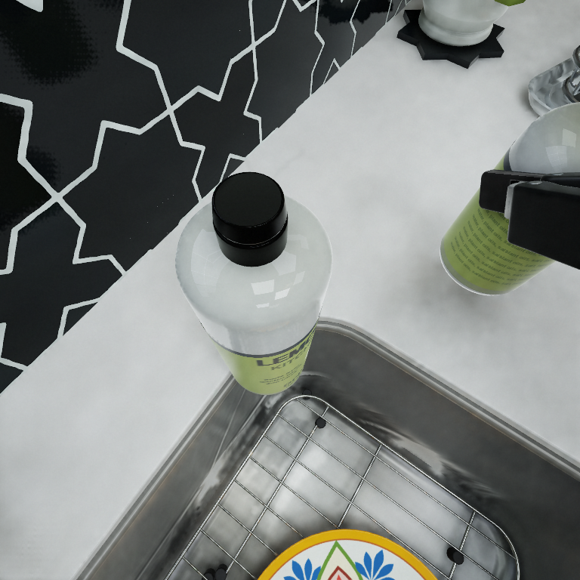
[INFO] estimated depth of the dish soap bottle near 251,337 (centimeters): 13
[INFO] less depth (the sink grid rack near 217,575 vs the black star-shaped slab near 414,35): sink grid rack
[INFO] point 507,122 z-depth (centimeters): 42
